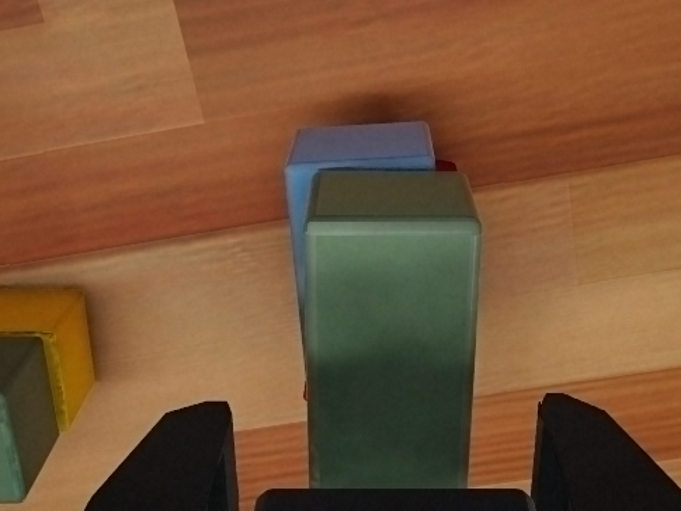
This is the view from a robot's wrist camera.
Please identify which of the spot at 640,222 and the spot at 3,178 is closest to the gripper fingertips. the spot at 640,222
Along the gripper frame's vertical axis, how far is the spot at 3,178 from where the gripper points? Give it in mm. 20 millimeters up
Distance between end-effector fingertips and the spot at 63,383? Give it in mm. around 107 millimeters
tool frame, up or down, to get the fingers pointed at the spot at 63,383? down
